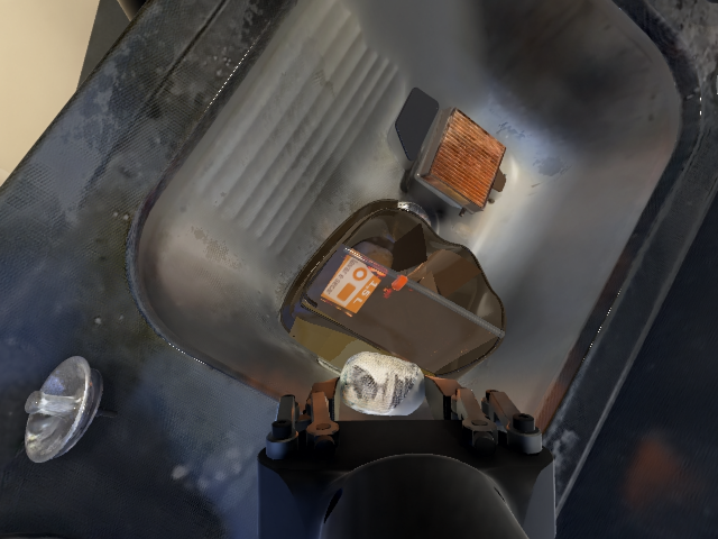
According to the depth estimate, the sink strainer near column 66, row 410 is 203 millimeters from the camera.
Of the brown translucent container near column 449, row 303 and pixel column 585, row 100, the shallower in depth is the brown translucent container near column 449, row 303.
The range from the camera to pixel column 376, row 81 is 437 millimeters.
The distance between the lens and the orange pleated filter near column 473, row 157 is 488 millimeters.
